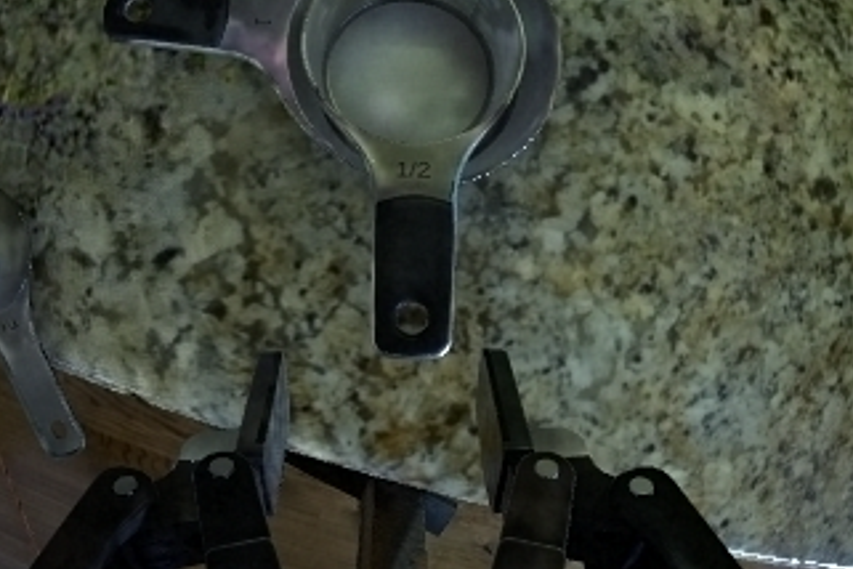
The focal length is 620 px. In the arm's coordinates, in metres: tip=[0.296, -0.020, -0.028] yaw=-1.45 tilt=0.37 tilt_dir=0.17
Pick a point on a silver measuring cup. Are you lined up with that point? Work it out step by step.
Silver measuring cup: pixel (458, 57)
Spot straight below the gripper: (384, 352)
Error right in the image ≈ 0.027 m
Error up in the image ≈ 0.097 m
Image right, in the arm's axes = (cos(yaw), sin(yaw)) = (cos(-1.45), sin(-1.45)) = (0.121, -0.993)
Image up, in the arm's axes = (-sin(yaw), cos(yaw)) = (0.993, 0.121)
Move = error right × image right + error up × image up = 0.027 × (0.121, -0.993) + 0.097 × (0.993, 0.121) = (0.100, -0.015) m
Target = tip + move = (0.296, -0.020) + (0.100, -0.015) = (0.396, -0.035) m
Length of the move = √(0.100² + (-0.015)²) = 0.101 m
Lined up (within 0.02 m)? 0.101 ≥ 0.02, so no
